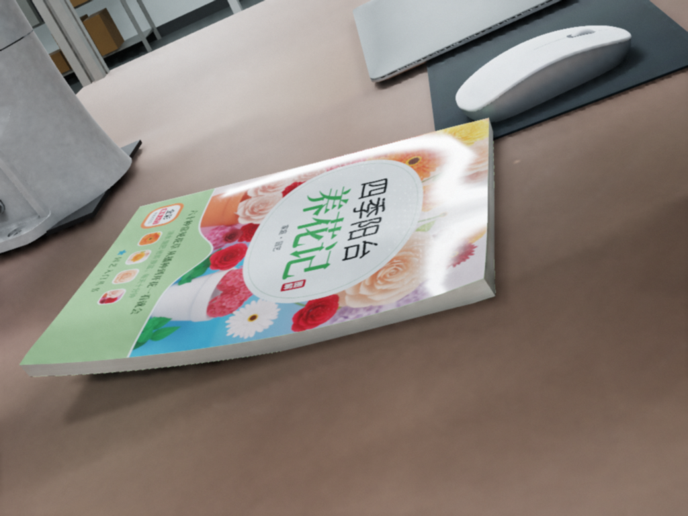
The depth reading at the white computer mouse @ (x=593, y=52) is 19.7 inches.
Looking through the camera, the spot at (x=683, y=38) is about 20.0 inches away.
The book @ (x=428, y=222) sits 16.6 inches from the camera.
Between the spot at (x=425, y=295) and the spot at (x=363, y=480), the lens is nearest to the spot at (x=363, y=480).
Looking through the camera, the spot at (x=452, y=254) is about 15.2 inches away.
